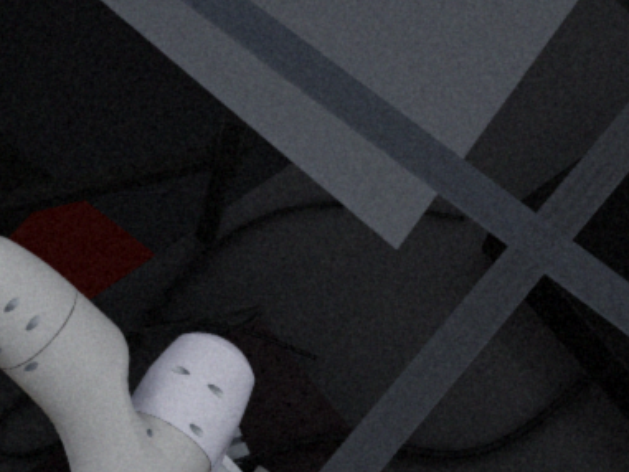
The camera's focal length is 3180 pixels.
closest between point (174, 420) and point (321, 289): Point (174, 420).
point (537, 329) z distance from camera: 3.81 metres.
point (410, 306) depth: 3.80 metres.
farther of point (250, 344) and point (78, 471): Point (250, 344).
point (96, 187) depth value: 3.55 metres.
